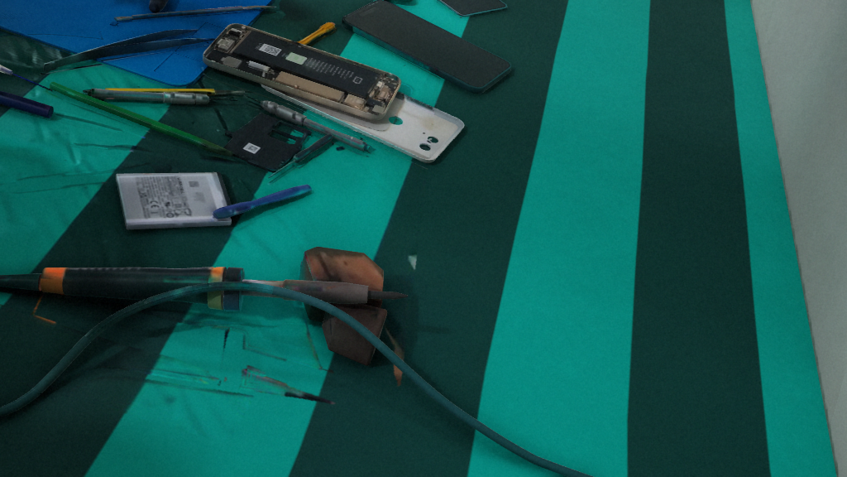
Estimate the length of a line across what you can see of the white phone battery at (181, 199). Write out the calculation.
Physical size: about 7.0 cm
Endpoints: (120, 202), (229, 197)
Size in the image = sqrt((229 - 120)^2 + (202 - 197)^2) = 109 px
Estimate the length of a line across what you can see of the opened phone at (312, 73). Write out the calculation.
Physical size: about 15.5 cm
Endpoints: (213, 41), (392, 100)
Size in the image = sqrt((392 - 213)^2 + (100 - 41)^2) = 188 px
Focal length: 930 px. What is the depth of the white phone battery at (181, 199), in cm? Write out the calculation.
Distance from the camera = focal length * physical size / size in the image = 930 * 7.0 / 109 = 59.7 cm
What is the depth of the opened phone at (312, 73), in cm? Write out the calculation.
Distance from the camera = focal length * physical size / size in the image = 930 * 15.5 / 188 = 76.7 cm
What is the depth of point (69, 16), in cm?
74.9
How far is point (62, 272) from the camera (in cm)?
51.8
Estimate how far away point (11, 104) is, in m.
0.639
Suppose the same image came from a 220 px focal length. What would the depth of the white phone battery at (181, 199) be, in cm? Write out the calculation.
Distance from the camera = focal length * physical size / size in the image = 220 * 7.0 / 109 = 14.1 cm
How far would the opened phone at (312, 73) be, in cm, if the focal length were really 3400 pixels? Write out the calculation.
Distance from the camera = focal length * physical size / size in the image = 3400 * 15.5 / 188 = 280.3 cm
